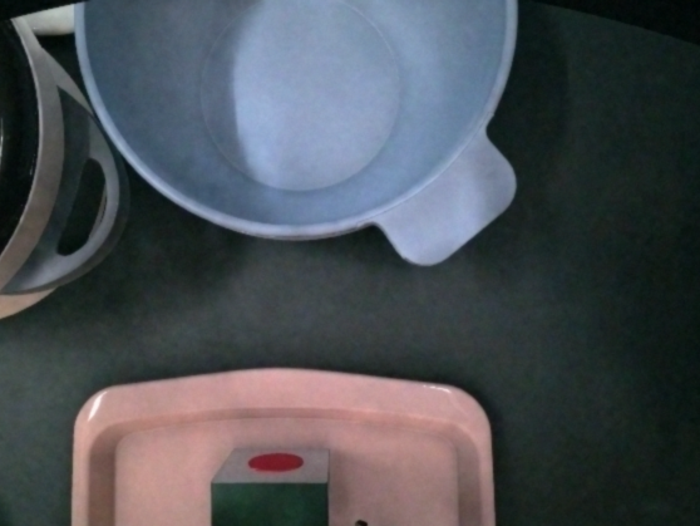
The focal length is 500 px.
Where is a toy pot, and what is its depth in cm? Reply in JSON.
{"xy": [40, 265], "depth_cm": 14.0}
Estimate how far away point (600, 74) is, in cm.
18.2
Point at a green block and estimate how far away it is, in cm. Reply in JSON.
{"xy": [267, 486], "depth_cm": 14.8}
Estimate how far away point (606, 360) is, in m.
0.18
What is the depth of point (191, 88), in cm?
18.2
